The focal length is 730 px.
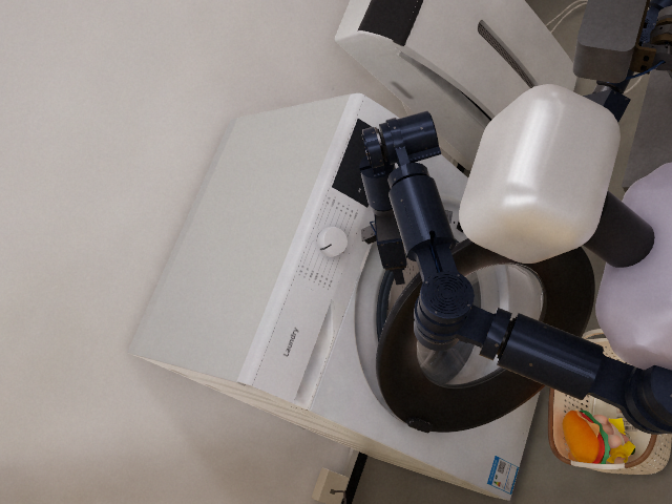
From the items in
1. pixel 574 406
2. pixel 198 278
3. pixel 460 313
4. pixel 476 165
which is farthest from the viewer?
pixel 574 406

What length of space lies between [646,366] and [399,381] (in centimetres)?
54.8

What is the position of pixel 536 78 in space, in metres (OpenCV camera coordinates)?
(0.548, -0.476, 2.014)

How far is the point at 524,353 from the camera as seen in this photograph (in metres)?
1.011

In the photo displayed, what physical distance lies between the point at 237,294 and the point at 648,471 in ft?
3.028

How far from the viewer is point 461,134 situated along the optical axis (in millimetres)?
2021

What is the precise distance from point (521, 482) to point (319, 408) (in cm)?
69.6

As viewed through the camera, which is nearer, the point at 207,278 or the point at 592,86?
the point at 207,278

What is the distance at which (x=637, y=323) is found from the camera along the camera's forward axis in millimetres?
863

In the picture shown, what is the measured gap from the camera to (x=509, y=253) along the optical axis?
832mm

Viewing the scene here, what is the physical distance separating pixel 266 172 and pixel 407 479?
972mm

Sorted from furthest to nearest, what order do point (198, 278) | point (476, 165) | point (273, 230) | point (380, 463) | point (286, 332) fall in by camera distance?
point (380, 463), point (198, 278), point (273, 230), point (286, 332), point (476, 165)

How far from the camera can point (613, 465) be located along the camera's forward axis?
146.5 centimetres

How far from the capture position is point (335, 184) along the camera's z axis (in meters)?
1.370

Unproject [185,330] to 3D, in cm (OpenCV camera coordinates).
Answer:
(-30.2, 15.7, 146.1)

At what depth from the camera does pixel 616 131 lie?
785mm

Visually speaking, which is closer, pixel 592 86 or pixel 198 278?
pixel 198 278

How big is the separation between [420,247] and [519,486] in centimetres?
96.9

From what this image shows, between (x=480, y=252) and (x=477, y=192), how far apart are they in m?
0.508

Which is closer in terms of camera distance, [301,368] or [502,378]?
[301,368]

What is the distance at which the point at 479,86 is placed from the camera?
1.855 meters

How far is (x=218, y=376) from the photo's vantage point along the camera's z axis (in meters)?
1.314

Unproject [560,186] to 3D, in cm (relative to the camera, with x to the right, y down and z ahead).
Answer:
(22.8, -6.7, 74.7)
